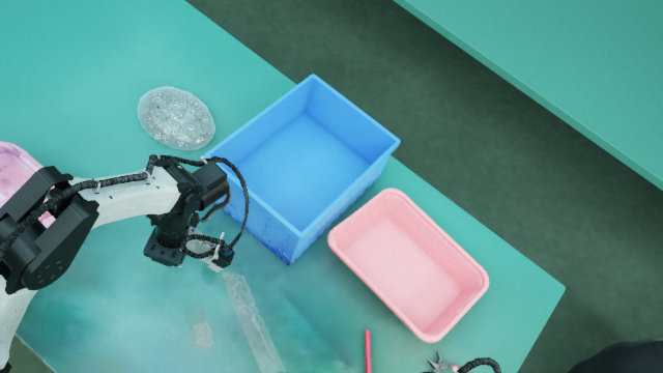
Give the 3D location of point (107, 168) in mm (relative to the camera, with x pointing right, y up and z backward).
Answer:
(-460, 37, -1266)

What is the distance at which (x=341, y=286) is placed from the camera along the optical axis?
4.072ft

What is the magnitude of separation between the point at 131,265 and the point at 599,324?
5.567 feet

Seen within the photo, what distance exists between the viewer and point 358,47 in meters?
2.677

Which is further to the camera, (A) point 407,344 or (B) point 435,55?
(B) point 435,55

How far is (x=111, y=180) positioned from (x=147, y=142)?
1.781 feet

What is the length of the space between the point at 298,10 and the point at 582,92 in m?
1.386

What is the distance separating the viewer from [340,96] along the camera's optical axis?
1351mm

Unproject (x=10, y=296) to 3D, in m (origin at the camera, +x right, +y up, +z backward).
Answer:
(-0.397, -0.137, -0.765)

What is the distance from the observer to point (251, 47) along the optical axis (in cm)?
252.8

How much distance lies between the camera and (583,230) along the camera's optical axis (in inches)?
94.41

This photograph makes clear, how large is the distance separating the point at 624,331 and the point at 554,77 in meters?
1.008

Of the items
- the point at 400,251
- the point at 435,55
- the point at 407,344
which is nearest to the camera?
the point at 407,344

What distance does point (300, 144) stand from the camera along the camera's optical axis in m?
1.406

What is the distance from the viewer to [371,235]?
4.312ft

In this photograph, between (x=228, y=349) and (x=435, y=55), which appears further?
(x=435, y=55)

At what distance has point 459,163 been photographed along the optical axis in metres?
2.441
